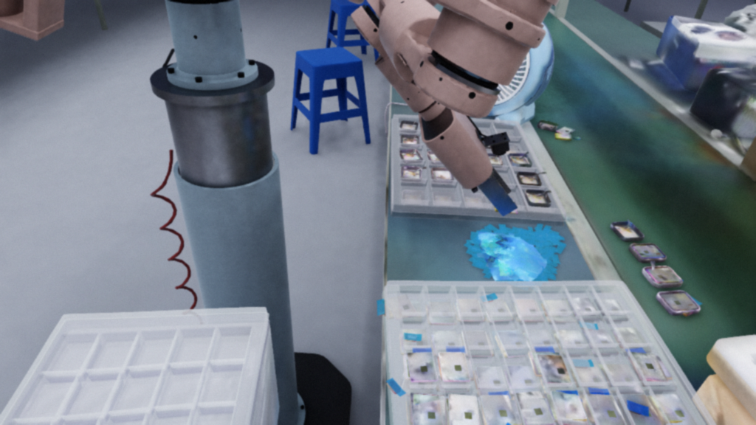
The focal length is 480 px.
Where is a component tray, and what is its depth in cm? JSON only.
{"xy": [528, 328], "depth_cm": 58.0}
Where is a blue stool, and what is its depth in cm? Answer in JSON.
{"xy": [310, 60], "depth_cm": 242.4}
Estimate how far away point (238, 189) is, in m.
0.774
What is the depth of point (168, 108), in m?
0.726
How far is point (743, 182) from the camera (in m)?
0.976
